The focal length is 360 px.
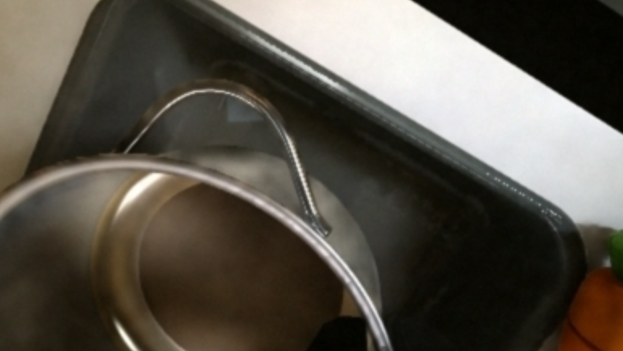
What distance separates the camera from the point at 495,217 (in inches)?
8.07

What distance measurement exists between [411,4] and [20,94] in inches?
6.63

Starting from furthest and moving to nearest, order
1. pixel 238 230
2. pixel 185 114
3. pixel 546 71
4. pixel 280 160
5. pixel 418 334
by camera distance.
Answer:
pixel 546 71 > pixel 185 114 > pixel 238 230 > pixel 280 160 > pixel 418 334

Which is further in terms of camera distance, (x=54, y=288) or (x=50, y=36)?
(x=50, y=36)

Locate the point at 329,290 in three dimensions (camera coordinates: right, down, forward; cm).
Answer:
(0.7, 4.3, 14.1)

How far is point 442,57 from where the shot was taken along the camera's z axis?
0.466 ft

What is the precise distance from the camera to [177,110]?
210mm

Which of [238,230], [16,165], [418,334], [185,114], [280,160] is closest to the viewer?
[418,334]

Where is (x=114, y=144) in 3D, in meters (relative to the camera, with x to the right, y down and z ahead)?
(-0.095, -0.016, 0.188)

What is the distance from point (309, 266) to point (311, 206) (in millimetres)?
57

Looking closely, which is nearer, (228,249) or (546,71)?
(228,249)

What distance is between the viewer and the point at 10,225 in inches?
4.06

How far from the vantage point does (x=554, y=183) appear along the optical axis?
0.15 m

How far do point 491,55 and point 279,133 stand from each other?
0.10 metres

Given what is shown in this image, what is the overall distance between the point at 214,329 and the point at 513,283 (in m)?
0.15

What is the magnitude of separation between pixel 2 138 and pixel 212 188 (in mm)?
105

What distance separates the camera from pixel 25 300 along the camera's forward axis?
0.416ft

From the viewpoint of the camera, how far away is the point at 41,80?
16.4 centimetres

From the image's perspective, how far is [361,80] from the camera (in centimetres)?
14.8

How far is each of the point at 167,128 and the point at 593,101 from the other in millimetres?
761

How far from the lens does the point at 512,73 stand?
140 mm

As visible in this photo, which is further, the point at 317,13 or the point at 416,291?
the point at 416,291

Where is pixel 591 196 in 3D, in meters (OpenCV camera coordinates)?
(0.124, 0.009, 0.150)
